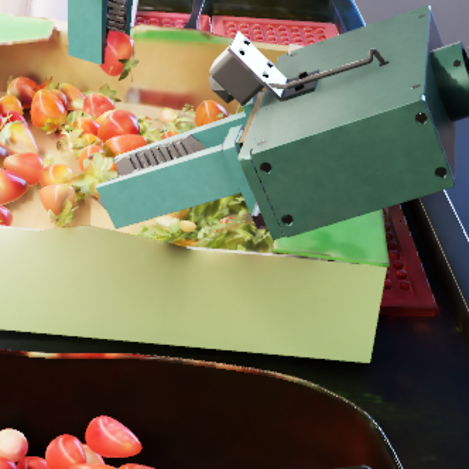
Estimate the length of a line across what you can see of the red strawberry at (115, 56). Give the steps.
True size ≈ 2.9 cm
Edge pixels: (109, 76), (124, 32)
Apparent size = sqrt((124 - 109)^2 + (76 - 32)^2) = 46 px
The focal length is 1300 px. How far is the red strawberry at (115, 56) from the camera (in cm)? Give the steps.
Depth = focal length * true size / apparent size = 1300 * 2.9 / 46 = 82.0 cm
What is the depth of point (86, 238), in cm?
74.1
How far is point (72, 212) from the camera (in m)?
0.897
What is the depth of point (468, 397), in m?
0.785
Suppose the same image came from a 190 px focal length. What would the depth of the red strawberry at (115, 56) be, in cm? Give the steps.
Depth = focal length * true size / apparent size = 190 * 2.9 / 46 = 12.0 cm
